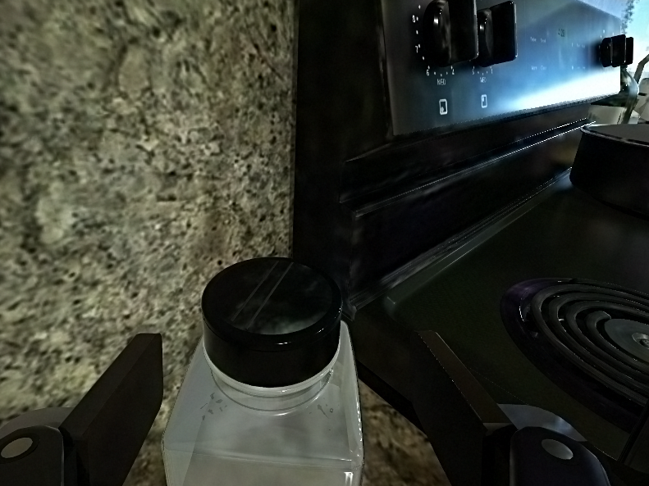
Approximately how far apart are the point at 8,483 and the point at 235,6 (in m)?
0.260

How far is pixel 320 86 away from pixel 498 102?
0.613 feet

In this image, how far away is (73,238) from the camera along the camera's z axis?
0.668ft

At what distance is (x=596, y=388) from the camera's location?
1.074ft

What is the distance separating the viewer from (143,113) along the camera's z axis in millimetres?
202

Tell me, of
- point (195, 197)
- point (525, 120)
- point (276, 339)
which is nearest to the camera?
point (276, 339)

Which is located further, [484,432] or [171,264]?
[171,264]

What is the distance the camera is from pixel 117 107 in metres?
0.190

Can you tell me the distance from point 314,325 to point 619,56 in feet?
2.445

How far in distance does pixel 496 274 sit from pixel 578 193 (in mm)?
373

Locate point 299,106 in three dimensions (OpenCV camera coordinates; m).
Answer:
(-0.024, -0.114, 0.272)

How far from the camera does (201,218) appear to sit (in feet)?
0.873

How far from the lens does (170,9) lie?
0.188 metres

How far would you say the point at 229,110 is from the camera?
245mm

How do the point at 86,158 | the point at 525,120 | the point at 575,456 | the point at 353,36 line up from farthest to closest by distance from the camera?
the point at 525,120, the point at 353,36, the point at 86,158, the point at 575,456

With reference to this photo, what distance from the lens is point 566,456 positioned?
6.4cm

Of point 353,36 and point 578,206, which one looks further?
point 578,206

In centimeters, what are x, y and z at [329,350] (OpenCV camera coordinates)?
(-0.1, 3.6, 13.4)

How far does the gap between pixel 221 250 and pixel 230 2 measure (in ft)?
0.623

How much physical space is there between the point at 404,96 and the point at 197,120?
0.144 meters

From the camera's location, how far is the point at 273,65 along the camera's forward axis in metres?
0.257

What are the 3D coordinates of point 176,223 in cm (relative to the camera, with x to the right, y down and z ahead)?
(-11.4, -1.7, 25.2)

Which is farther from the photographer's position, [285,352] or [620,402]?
[620,402]
